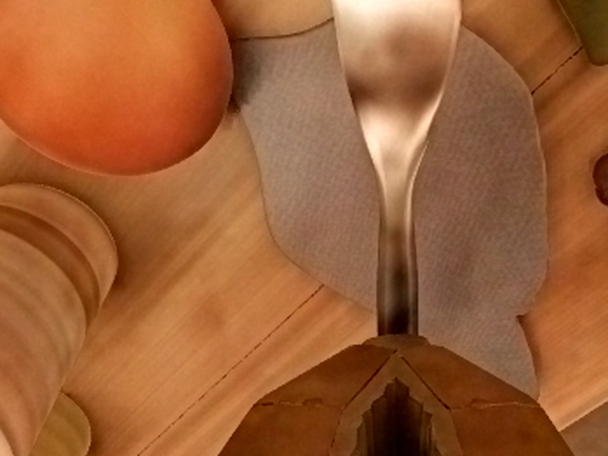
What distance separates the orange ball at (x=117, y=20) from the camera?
Approximately 6.7 in.
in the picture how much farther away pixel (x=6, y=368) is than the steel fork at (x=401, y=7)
Approximately 3.1 in.
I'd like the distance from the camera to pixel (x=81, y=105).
Approximately 6.8 in.
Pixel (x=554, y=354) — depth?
Approximately 10.7 in.
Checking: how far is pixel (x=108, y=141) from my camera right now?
Approximately 7.1 in.
